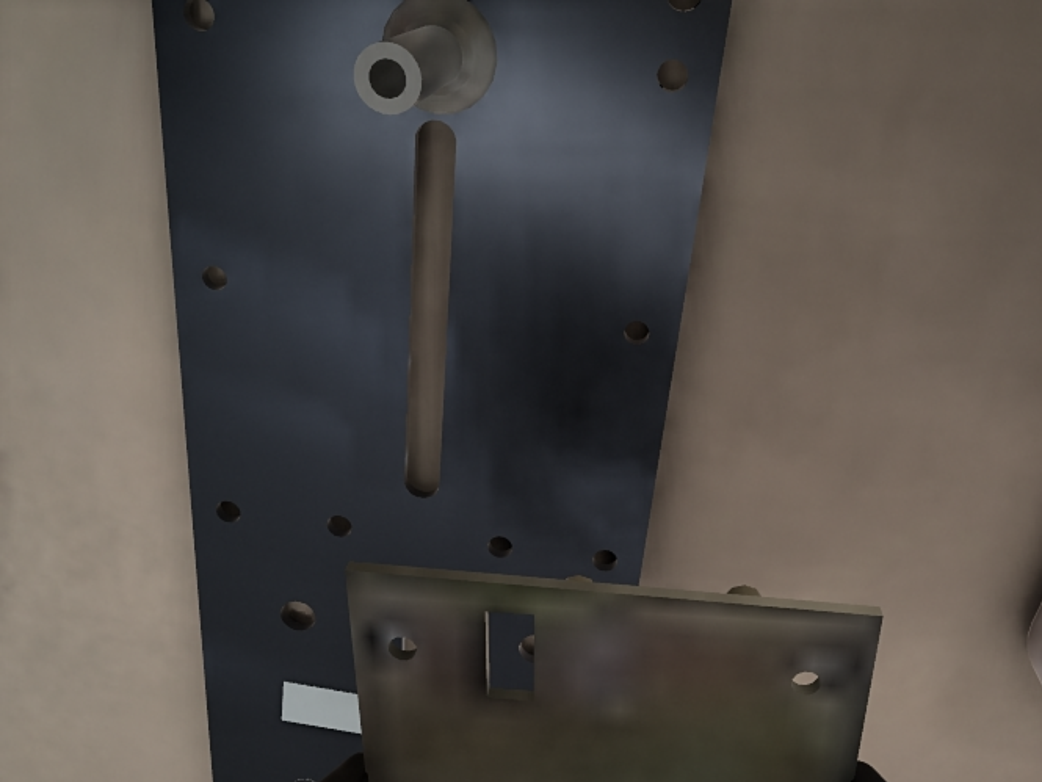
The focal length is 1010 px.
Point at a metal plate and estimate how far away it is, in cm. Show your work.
Position in the image: (693, 745)
Opposite edges: (362, 731), (856, 761)
Size in pixels = sqrt((856 - 362)**2 + (761 - 731)**2) = 495 px
Physical size ~ 4.9 cm
Depth = focal length * physical size / size in pixels = 1010 * 4.9 / 495 = 10.0 cm
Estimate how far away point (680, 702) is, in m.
0.098
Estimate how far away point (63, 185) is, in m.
0.145
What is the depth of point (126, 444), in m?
0.163
